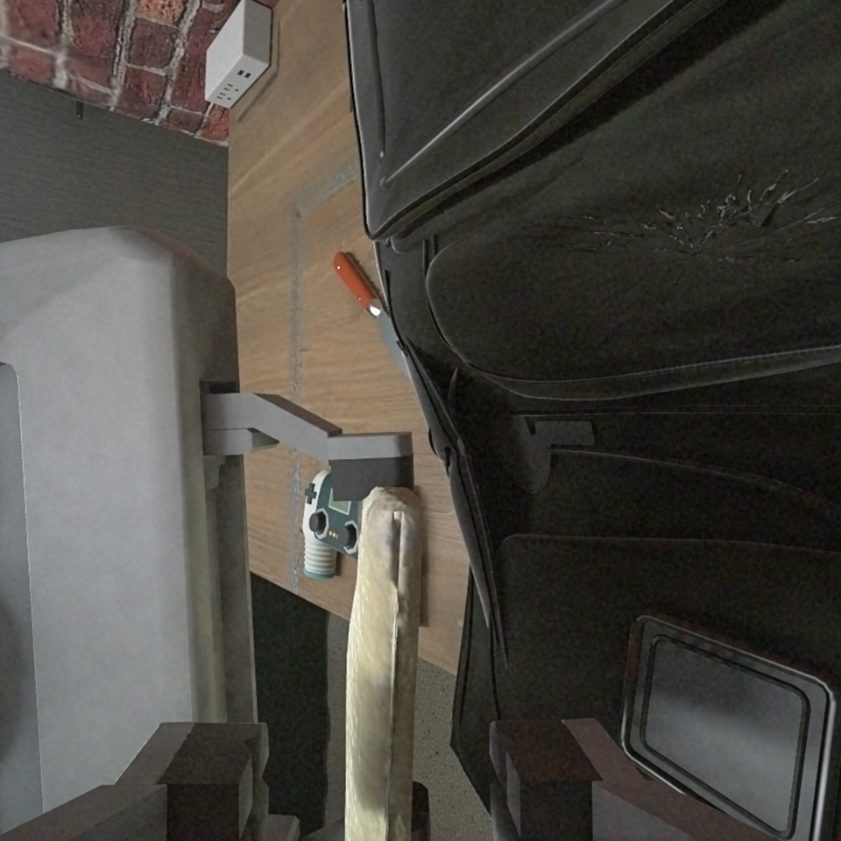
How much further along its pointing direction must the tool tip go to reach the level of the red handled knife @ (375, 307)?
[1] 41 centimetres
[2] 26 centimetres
1

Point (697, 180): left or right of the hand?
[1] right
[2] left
1

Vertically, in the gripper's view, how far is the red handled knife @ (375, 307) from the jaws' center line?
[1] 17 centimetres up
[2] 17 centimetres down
1

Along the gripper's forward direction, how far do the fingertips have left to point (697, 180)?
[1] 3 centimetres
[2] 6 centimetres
2

